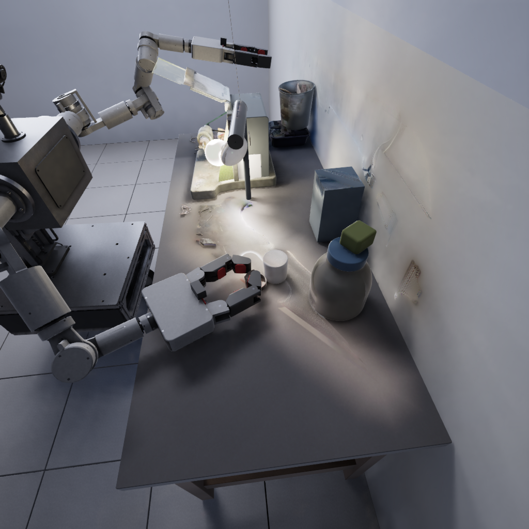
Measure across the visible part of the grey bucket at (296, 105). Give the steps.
True size ≈ 21.7 cm
Opposite edges: (296, 80), (296, 130)
Size in the image = 130 − 80 = 50 px
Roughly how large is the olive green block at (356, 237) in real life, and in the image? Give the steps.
True size ≈ 7.0 cm
Opposite edges: (348, 249), (366, 224)
Size in the image = √((366 − 348)² + (249 − 224)²) = 31 px
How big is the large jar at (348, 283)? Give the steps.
True size ≈ 14.3 cm
Opposite edges: (312, 269), (369, 291)
Size in the image = √((369 − 312)² + (291 − 269)²) = 61 px
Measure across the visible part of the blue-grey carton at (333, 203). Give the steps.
True size ≈ 15.5 cm
Opposite edges: (311, 201), (359, 207)
Size in the image = √((359 − 311)² + (207 − 201)²) = 48 px
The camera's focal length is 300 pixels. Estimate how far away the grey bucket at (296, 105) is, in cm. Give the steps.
Distance from the camera = focal length × true size ÷ size in the image = 300 × 21.7 ÷ 50 = 130.2 cm
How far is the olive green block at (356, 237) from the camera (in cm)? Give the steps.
Distance from the camera = focal length × true size ÷ size in the image = 300 × 7.0 ÷ 31 = 67.7 cm
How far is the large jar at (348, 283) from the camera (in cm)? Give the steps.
Distance from the camera = focal length × true size ÷ size in the image = 300 × 14.3 ÷ 61 = 70.3 cm
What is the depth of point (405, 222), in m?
0.686
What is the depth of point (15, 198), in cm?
87.1
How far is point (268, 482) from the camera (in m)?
1.128
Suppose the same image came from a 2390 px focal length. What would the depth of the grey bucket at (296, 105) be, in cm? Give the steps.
Distance from the camera = focal length × true size ÷ size in the image = 2390 × 21.7 ÷ 50 = 1037.3 cm
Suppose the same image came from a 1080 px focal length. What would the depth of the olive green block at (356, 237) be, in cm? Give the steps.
Distance from the camera = focal length × true size ÷ size in the image = 1080 × 7.0 ÷ 31 = 243.9 cm
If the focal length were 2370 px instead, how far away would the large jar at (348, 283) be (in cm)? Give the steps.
Distance from the camera = focal length × true size ÷ size in the image = 2370 × 14.3 ÷ 61 = 555.6 cm
